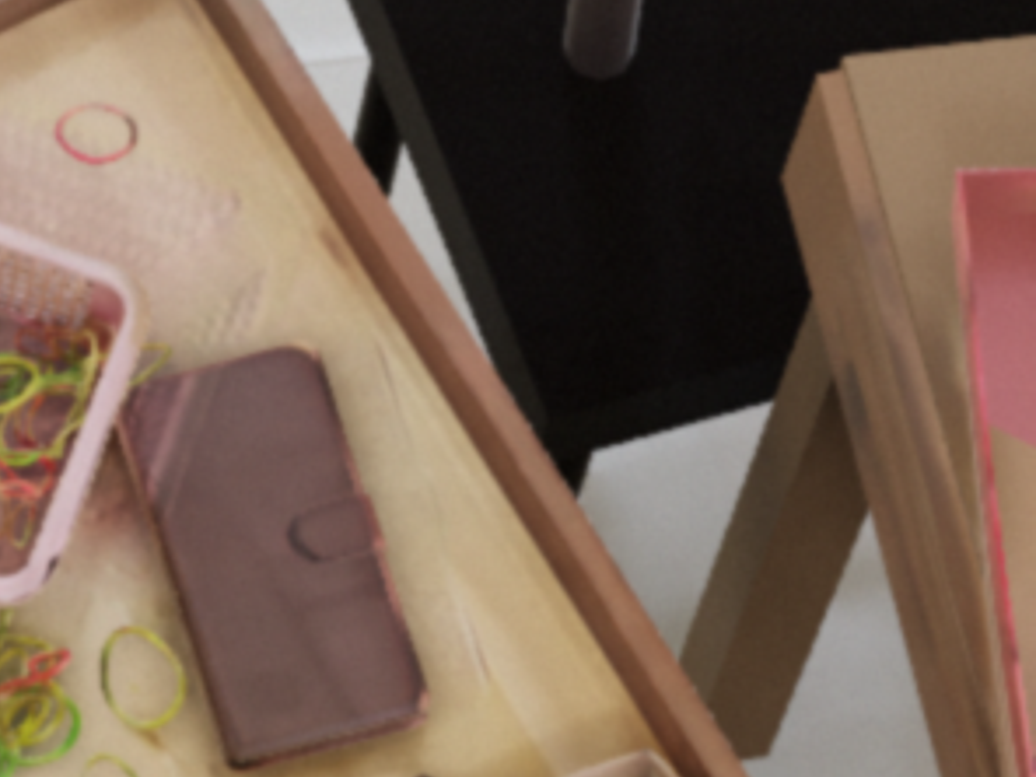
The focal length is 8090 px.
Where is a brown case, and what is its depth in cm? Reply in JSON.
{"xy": [302, 624], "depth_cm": 340.2}
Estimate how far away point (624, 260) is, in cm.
385.0
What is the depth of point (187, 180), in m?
3.49
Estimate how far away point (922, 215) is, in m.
3.48
